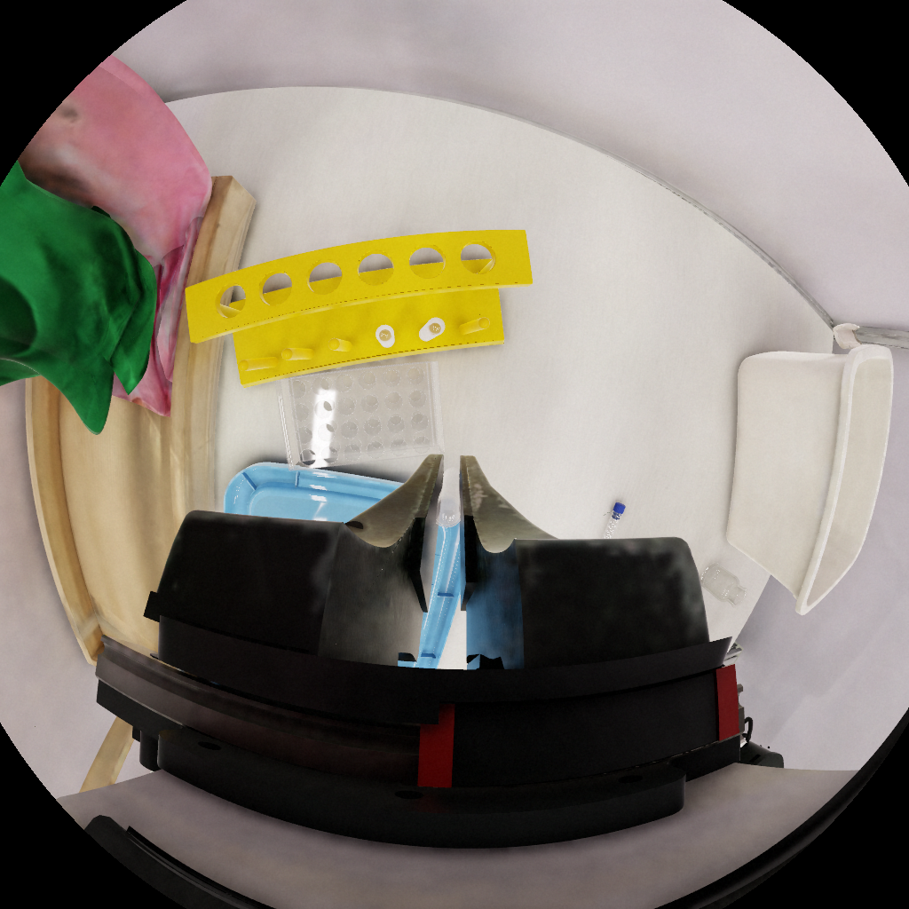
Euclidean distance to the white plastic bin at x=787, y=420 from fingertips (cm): 41.6
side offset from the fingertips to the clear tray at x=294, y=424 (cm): 13.0 to the left
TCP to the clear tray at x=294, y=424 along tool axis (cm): 8.8
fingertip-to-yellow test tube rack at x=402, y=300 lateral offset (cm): 4.7 to the left
